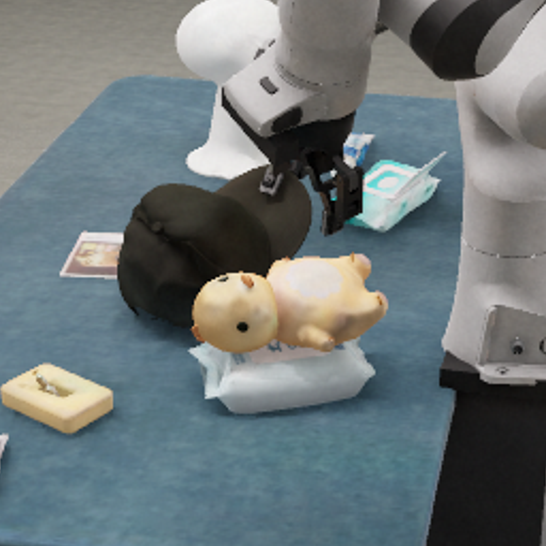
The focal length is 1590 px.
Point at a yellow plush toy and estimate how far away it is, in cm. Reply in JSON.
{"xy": [297, 291], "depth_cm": 175.5}
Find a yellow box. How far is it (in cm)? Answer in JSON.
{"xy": [79, 397], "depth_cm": 174.3}
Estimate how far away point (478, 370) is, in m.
1.820
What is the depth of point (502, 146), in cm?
177.8
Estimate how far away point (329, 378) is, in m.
1.779
